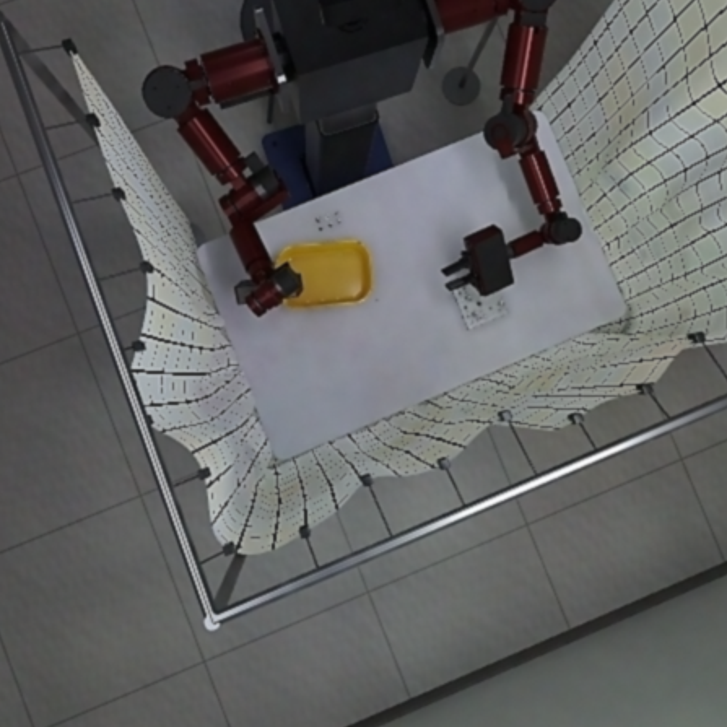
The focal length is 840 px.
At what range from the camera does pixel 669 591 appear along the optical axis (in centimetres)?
295.6

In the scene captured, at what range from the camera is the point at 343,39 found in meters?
1.682

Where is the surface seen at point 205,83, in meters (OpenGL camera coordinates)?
(-0.333, 0.591, -1.746)

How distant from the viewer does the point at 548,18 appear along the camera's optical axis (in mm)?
3039

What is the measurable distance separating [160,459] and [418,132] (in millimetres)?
2139

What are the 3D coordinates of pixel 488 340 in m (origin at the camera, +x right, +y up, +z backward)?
(0.332, 0.062, -2.238)

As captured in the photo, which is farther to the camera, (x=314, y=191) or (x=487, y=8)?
(x=314, y=191)

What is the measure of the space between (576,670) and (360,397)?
1.184 metres

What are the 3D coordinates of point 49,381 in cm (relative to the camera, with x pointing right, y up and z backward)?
(-108.1, -6.1, -288.6)

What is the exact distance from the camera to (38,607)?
2861 mm

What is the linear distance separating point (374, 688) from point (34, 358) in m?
1.624

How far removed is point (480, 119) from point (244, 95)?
4.701ft

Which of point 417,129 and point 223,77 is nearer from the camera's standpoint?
point 223,77

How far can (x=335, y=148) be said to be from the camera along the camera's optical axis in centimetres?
231.7

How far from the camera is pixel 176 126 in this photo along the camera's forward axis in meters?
2.941

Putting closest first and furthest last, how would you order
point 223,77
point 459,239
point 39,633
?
1. point 223,77
2. point 459,239
3. point 39,633

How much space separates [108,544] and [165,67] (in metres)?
1.748

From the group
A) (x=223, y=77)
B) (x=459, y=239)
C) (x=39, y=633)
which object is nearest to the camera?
(x=223, y=77)

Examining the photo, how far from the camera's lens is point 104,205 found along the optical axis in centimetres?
291.7

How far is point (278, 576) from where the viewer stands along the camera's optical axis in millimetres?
2915

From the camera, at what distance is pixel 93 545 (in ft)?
9.446

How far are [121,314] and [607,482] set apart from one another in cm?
180.2

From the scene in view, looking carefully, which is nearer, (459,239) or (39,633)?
(459,239)
